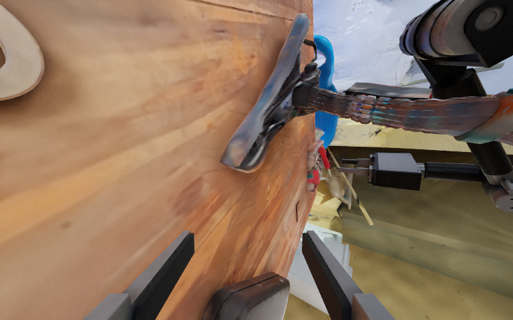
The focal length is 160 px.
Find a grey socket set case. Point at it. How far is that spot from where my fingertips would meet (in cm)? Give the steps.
Where the fingertips would meet: pixel (248, 242), depth ≈ 9.6 cm
Grey socket set case: pixel (312, 158), depth ≈ 49.2 cm
Forward = object depth − fingertip depth = 49.2 − 9.6 = 39.6 cm
Right of the fingertips ≈ 17.4 cm
Down from the fingertips ≈ -5.4 cm
Straight-line distance = √(forward² + right² + down²) = √(39.6² + 17.4² + (-5.4)²) = 43.6 cm
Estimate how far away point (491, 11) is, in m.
0.157
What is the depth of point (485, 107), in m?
0.108
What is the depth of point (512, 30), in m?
0.157
